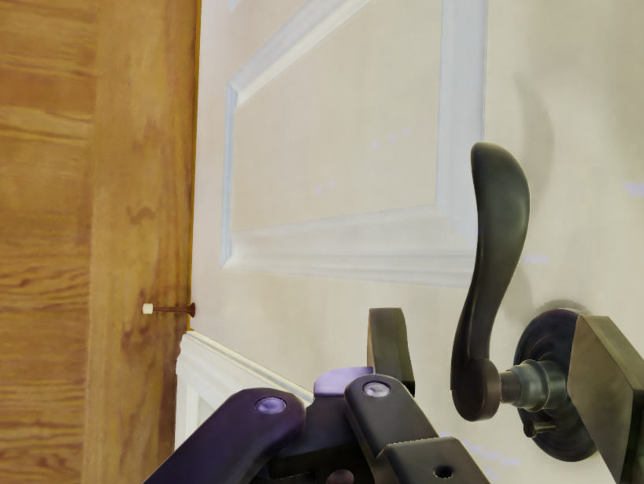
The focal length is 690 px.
Question: is the camera less than 200 cm away from the surface at (55, 5)
(yes/no)
Answer: yes

Question: In terms of distance from the camera, does the surface at (427, 244) exceed the surface at (153, 273)? (yes/no)
Answer: no

Question: So how far away from us is the surface at (271, 28) in this picture? A rough figure will do.
Answer: 76 cm.

Question: Range to the surface at (187, 281)? A rough figure will do.
Answer: That's 115 cm.

Question: Checking: how far is the surface at (184, 437) from my camera right now? A rough figure will do.
Answer: The surface at (184, 437) sits about 105 cm away.

Question: Range to the surface at (379, 83)? A rough figure will do.
Answer: I'd say 49 cm.

